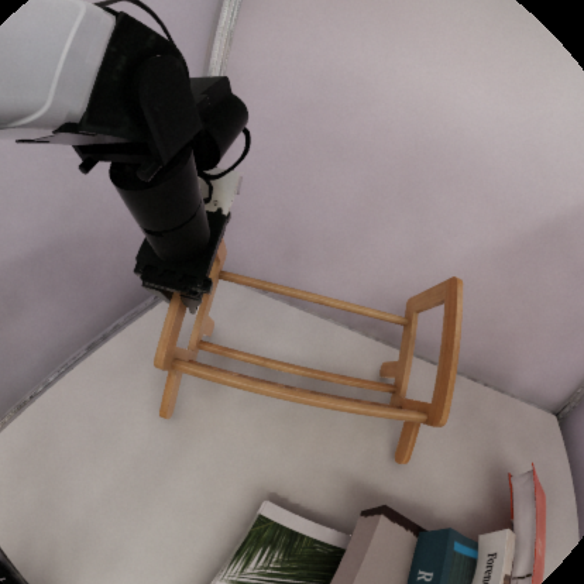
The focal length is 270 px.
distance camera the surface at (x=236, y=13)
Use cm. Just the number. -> 35.0
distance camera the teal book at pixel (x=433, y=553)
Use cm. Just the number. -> 14.9
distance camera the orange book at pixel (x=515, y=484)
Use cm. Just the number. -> 22.6
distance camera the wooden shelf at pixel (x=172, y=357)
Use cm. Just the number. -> 27.9
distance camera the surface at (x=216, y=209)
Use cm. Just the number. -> 25.4
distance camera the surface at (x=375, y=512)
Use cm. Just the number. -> 19.5
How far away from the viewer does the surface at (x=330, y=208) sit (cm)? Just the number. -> 51.8
